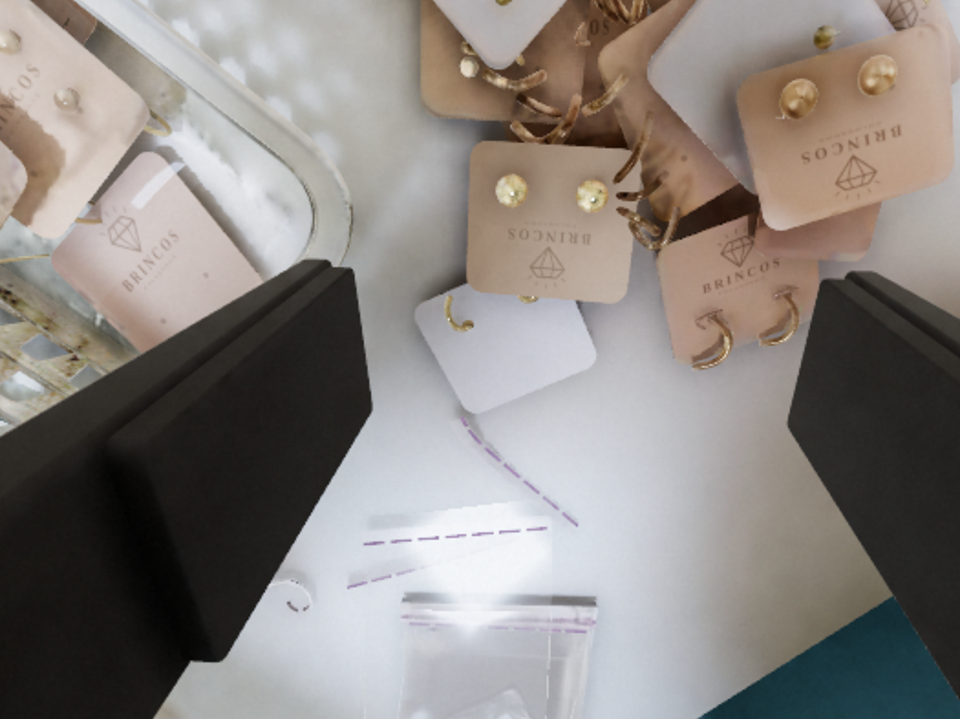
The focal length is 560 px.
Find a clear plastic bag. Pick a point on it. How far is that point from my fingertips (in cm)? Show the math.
Where the fingertips would meet: at (579, 348), depth ≈ 7.7 cm
Clear plastic bag: at (428, 604), depth ≈ 20.9 cm
Forward = object depth - fingertip depth = 20.9 - 7.7 = 13.2 cm
Right of the fingertips ≈ -4.5 cm
Down from the fingertips ≈ 9.6 cm
Distance = sqrt(forward^2 + right^2 + down^2) = sqrt(13.2^2 + (-4.5)^2 + 9.6^2) = 16.9 cm
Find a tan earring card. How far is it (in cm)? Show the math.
Location: (556, 229)
Edge pixels: (468, 216), (628, 226)
Span in pixels = sqrt((628 - 468)^2 + (226 - 216)^2) = 160 px
Actual span ≈ 4.8 cm
Distance from the camera = focal length * actual span / span in pixels = 560 * 4.8 / 160 = 16.8 cm
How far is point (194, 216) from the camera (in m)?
0.170
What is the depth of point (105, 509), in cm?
3.8
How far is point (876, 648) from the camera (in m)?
0.276
